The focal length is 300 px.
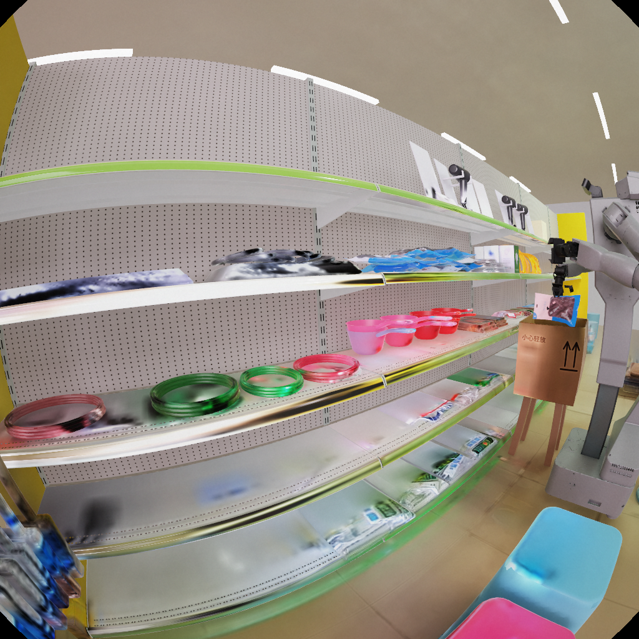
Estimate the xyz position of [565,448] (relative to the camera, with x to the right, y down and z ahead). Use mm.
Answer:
(1350, 710, 1132)

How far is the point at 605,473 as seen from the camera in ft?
2.601

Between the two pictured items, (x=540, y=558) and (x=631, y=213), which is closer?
(x=540, y=558)

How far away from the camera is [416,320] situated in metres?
1.175

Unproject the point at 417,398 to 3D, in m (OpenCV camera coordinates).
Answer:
(0.494, 0.397, 1.409)

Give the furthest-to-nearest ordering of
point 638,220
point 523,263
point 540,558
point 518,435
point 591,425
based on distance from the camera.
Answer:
point 523,263, point 518,435, point 591,425, point 638,220, point 540,558

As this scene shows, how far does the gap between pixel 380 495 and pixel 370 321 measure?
31.81 inches

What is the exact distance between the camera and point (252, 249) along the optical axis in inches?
29.60

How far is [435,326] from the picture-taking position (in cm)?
133.1

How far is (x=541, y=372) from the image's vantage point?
1344 mm

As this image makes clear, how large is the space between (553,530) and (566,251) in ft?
3.330

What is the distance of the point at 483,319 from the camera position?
5.176 ft

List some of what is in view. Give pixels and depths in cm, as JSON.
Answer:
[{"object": "plastic packet", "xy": [564, 308], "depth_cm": 129.0}, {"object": "brown cardboard box", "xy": [538, 374], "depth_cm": 136.2}, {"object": "white display stand", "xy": [444, 175], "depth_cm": 130.6}, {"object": "brown stool", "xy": [528, 402], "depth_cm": 148.1}]

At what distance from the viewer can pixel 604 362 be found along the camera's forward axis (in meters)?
0.947

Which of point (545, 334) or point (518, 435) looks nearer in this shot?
point (545, 334)

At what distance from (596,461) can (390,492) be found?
1.132m

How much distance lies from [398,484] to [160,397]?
3.700 ft

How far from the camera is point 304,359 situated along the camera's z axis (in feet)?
3.535
